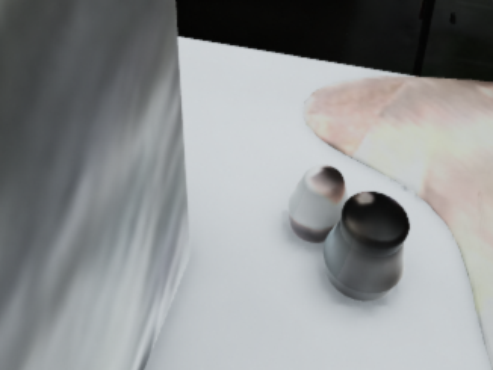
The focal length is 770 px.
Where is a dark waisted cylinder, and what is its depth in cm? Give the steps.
Pixel: (369, 268)
Opposite edges: (344, 295), (393, 199)
Span in pixels = √((393 - 344)² + (295 - 199)²) = 108 px
Real span ≈ 7.6 cm
Distance from the camera = focal length × real span / span in pixels = 770 × 7.6 / 108 = 54.2 cm
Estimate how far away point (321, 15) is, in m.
1.92
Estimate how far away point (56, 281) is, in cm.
32.0
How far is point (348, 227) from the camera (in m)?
0.51
